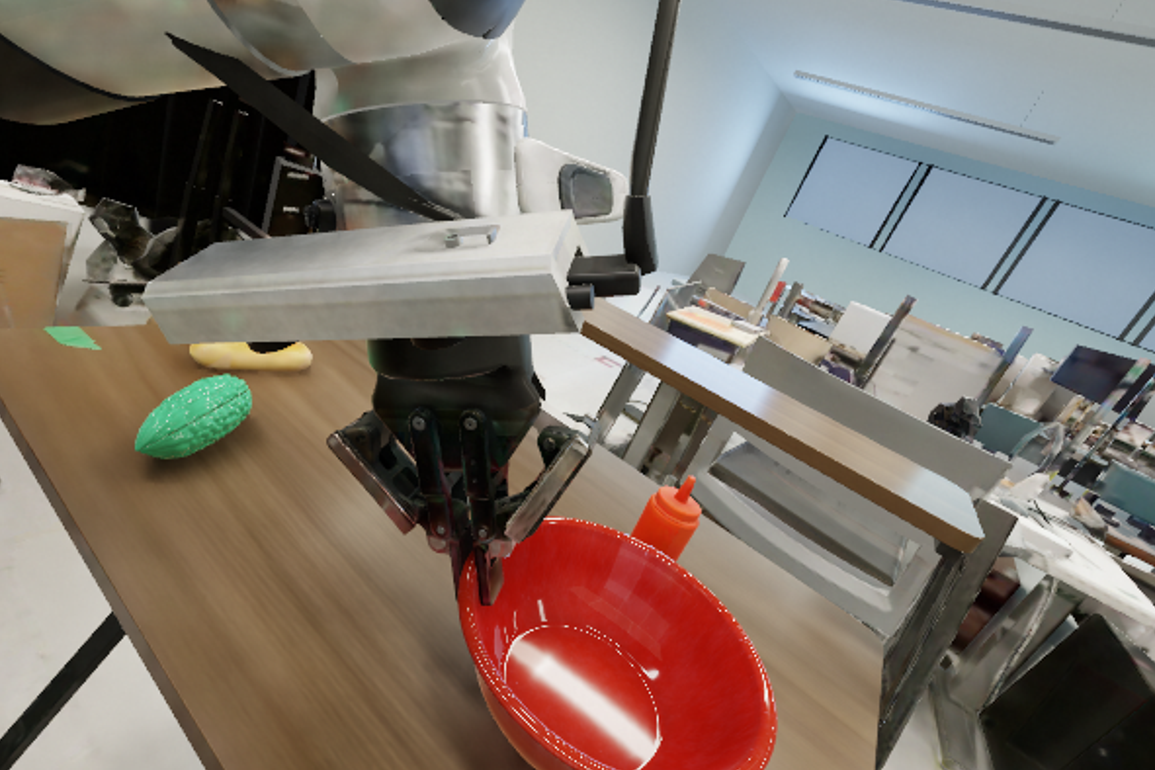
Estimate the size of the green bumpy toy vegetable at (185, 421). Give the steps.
True span ≈ 8.4 cm
Opposite edges: (134, 447), (249, 390)
Apparent span = √((249 − 134)² + (447 − 390)²) = 128 px
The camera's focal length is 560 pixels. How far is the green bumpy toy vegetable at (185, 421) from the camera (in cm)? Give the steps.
Distance = focal length × true span / apparent span = 560 × 8.4 / 128 = 36.8 cm
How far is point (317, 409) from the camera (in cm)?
48.4
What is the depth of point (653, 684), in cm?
30.8
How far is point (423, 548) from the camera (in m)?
0.38
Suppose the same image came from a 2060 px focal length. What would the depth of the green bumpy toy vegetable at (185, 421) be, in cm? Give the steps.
Distance = focal length × true span / apparent span = 2060 × 8.4 / 128 = 135.2 cm
